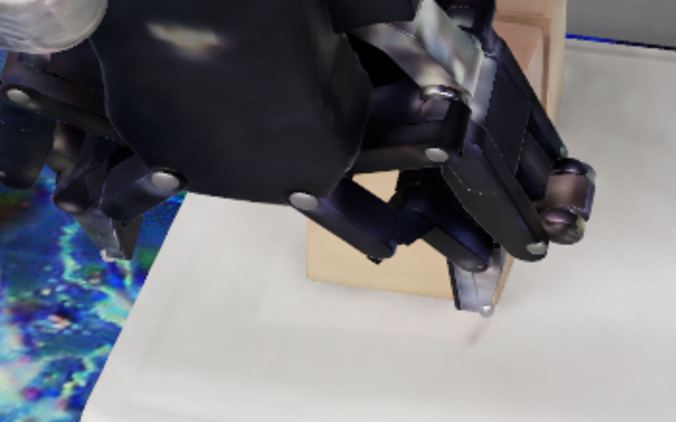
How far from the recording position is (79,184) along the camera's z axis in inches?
34.06

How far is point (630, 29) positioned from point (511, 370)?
58.6 centimetres

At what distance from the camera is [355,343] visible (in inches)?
40.55

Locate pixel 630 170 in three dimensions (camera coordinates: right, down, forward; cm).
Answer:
(8.9, -1.2, 110.8)

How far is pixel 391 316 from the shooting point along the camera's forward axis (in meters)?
1.041

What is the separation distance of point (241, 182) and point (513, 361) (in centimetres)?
21.9

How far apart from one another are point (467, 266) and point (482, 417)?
148 mm

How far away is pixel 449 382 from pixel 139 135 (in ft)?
0.723

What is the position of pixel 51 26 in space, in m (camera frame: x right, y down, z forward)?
(-0.050, -0.032, 0.642)

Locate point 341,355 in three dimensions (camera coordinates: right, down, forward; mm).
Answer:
(1, 40, 1025)

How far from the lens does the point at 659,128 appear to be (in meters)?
1.129

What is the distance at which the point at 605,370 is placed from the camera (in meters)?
1.019

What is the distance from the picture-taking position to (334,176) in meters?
0.811

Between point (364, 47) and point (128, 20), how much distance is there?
0.075 metres

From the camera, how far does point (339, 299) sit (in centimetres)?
104.9

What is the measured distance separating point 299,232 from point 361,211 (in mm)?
249

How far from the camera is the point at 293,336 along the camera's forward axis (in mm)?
1033

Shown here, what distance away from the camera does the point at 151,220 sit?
4.748 ft
